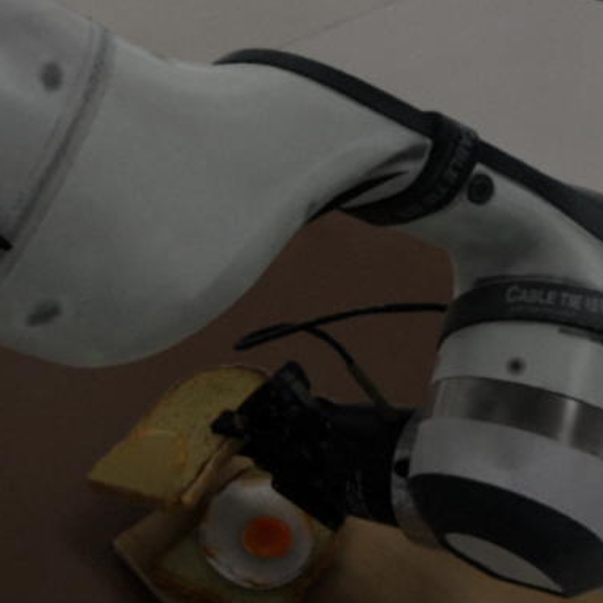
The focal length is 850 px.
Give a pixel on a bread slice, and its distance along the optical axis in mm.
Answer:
(165, 434), 663 mm

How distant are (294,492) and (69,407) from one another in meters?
0.304

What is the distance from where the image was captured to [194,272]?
26.0 centimetres

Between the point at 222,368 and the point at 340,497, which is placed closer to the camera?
the point at 340,497

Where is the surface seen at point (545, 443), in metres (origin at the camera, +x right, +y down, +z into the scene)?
(0.099, 0.058, 0.357)

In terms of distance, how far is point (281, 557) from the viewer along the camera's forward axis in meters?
0.640

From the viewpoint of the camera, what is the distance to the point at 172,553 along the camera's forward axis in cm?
65.2

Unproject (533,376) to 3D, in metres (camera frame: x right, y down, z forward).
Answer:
(0.097, 0.032, 0.367)

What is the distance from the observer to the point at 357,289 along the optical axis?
3.126 ft

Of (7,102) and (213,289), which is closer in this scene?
(7,102)

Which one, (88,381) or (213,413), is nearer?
(213,413)

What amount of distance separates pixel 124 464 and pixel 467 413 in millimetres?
353

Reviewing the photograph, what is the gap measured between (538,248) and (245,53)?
15.8 cm

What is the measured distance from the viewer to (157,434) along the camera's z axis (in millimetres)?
667

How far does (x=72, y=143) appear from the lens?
232 mm

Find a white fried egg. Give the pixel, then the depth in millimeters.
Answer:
[264,554], 639 millimeters

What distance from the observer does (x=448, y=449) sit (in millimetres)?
372

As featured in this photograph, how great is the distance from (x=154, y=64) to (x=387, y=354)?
63.0 cm

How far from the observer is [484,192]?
35.9cm
